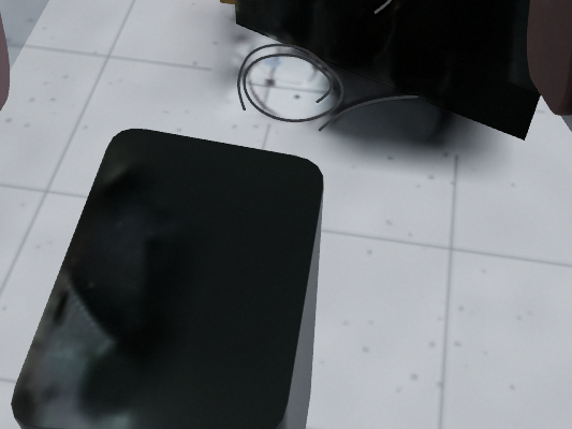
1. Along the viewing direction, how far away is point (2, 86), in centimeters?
The depth is 13.8 cm.
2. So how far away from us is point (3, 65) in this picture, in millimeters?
139 mm.
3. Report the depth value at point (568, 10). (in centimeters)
Roughly 11.6 cm.
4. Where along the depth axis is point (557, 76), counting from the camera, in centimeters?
Approximately 12.2 cm.
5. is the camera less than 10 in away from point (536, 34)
Yes.
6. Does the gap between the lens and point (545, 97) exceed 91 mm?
Yes.
